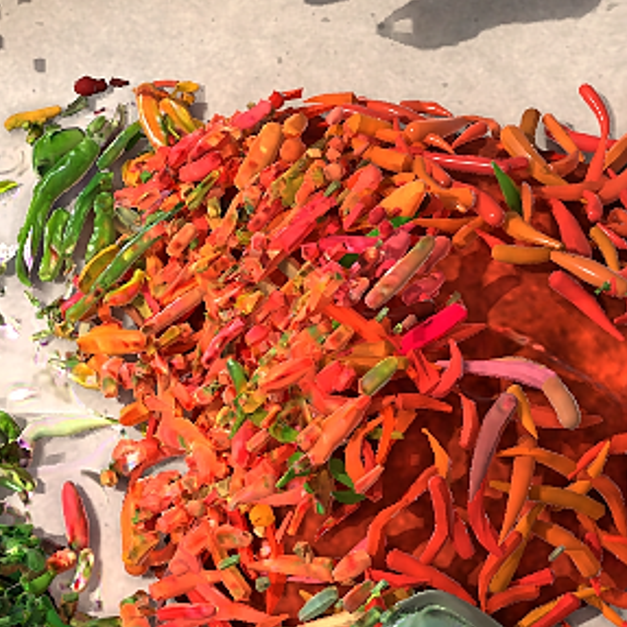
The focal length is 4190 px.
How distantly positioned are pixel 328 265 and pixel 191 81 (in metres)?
0.405

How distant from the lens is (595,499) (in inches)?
174.61

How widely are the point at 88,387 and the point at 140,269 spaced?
0.480 feet

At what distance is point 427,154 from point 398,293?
0.185 metres

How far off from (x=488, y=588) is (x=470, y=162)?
485mm

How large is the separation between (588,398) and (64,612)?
605 mm

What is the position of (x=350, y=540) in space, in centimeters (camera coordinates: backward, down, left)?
(-441.1, 23.9, -3.9)

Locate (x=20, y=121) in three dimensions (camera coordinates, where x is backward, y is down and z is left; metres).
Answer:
(-4.743, -0.217, 0.331)

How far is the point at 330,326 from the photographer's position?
4.392 metres

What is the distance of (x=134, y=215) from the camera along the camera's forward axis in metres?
4.678

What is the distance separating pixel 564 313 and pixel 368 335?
24.0 centimetres

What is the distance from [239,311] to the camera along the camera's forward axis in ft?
14.750

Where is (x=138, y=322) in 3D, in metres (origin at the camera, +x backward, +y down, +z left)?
(-4.615, 0.010, 0.192)

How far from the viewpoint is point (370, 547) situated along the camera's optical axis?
172.44 inches

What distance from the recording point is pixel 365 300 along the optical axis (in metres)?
4.380

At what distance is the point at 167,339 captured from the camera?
4573mm

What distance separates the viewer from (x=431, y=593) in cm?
437.2

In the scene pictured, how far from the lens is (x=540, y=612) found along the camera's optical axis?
14.533 ft
